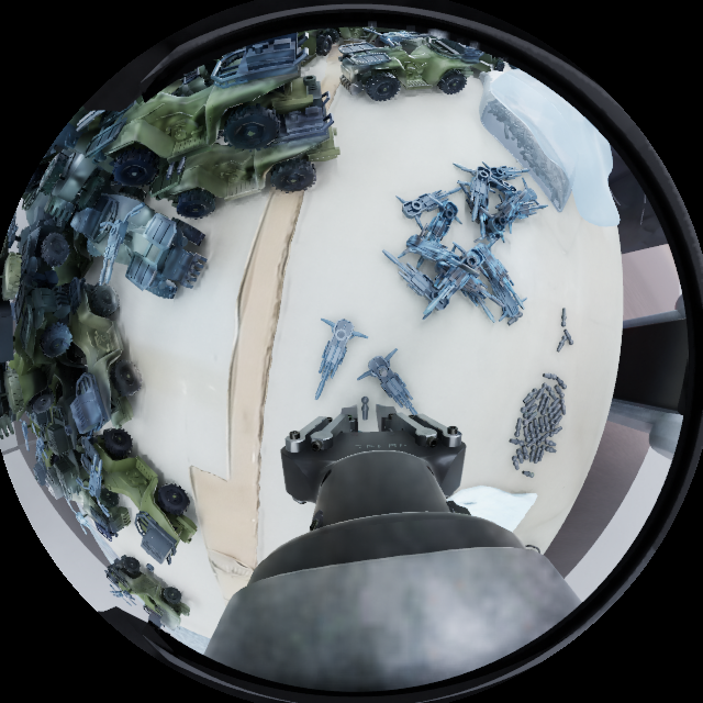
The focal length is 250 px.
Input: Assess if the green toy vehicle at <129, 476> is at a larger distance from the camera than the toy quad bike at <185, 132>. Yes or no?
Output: yes
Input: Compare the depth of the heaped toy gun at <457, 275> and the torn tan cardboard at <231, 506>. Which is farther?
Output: The torn tan cardboard is further away.
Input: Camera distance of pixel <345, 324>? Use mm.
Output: Approximately 223 mm.
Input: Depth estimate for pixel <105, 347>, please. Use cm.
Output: The camera is 21.1 cm from pixel <105, 347>.
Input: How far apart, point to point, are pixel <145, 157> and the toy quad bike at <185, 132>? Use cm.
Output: roughly 3.9 cm
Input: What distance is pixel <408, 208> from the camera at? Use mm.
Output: Approximately 219 mm.
